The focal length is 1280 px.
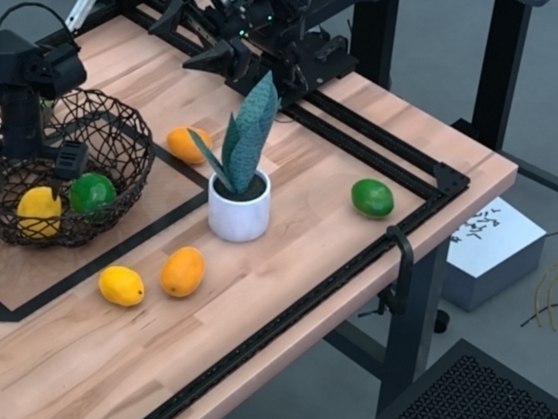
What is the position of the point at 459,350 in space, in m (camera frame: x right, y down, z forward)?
(0.310, 0.242, 2.209)

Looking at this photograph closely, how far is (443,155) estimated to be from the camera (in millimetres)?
2139

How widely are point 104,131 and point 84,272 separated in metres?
0.272

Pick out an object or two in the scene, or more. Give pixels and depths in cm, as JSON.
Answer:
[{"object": "yellow lemon", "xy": [113, 279], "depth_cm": 182.9}, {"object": "green plant", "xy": [239, 177], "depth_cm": 190.4}, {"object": "dark green fruit", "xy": [381, 201], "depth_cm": 198.7}, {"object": "dark brown wire basket", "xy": [16, 239], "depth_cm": 186.5}]

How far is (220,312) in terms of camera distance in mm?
1855

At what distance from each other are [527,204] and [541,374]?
569mm

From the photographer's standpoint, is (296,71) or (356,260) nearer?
(356,260)

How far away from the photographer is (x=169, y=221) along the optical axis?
198.6cm

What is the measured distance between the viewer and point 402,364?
240.8 cm

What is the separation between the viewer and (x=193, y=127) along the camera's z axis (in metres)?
2.162

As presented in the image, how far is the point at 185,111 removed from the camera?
7.193ft

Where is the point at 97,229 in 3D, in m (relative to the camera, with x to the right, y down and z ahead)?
(-0.274, 0.030, 1.937)

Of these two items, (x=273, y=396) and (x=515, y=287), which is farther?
(x=515, y=287)

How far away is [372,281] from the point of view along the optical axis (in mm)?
1916

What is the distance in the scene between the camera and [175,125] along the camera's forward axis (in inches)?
85.17

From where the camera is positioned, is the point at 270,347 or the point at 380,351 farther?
the point at 380,351

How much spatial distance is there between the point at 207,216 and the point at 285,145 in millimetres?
217

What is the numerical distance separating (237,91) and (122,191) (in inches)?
12.43
